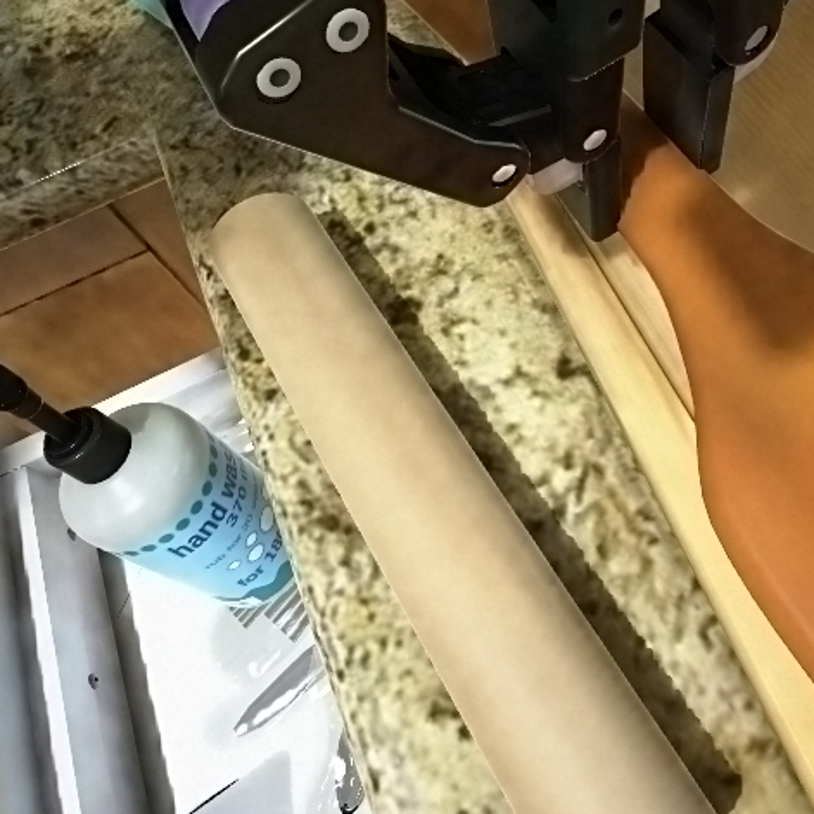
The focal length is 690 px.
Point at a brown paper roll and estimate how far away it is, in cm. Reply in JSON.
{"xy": [614, 756], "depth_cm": 18.3}
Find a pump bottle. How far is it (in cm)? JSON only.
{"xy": [168, 510], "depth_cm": 28.5}
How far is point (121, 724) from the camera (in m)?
0.36
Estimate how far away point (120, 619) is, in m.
0.39
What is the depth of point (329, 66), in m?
0.08
